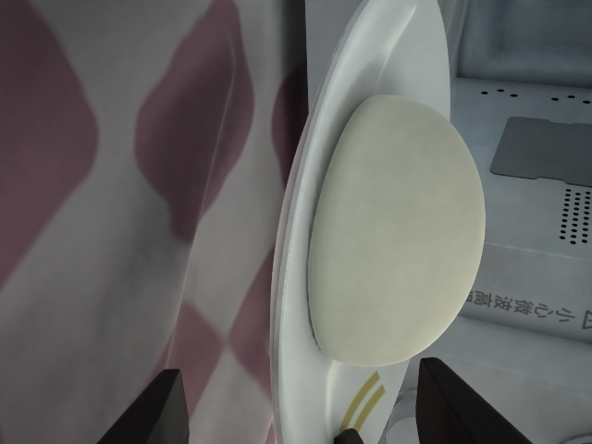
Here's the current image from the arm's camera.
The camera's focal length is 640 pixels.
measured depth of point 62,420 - 20.7 cm
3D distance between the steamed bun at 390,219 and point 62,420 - 12.5 cm
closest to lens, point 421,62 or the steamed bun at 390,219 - the steamed bun at 390,219
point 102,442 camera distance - 8.2 cm
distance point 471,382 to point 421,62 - 16.8 cm
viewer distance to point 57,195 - 18.8 cm
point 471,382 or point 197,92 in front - point 197,92
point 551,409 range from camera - 30.3 cm
